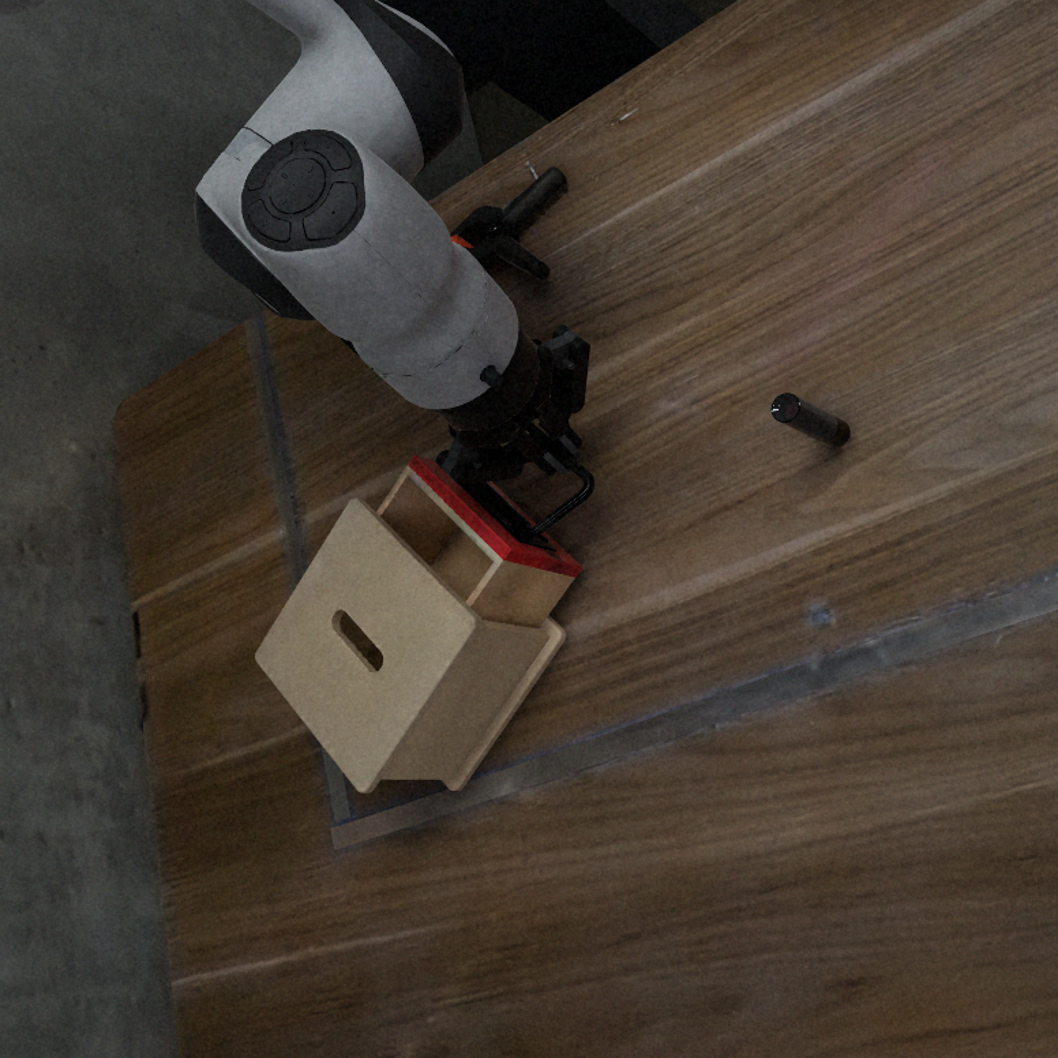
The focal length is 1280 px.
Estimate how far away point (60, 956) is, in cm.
105.3
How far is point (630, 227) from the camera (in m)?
0.95
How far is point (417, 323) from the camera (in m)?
0.69
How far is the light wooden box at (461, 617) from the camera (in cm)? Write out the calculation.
Physical size ≈ 18.2 cm
Edge pixels: (332, 529), (542, 673)
Apparent size = sqrt((542 - 332)^2 + (673 - 529)^2) = 255 px
Distance = focal length * physical size / apparent size = 1280 * 18.2 / 255 = 91.4 cm
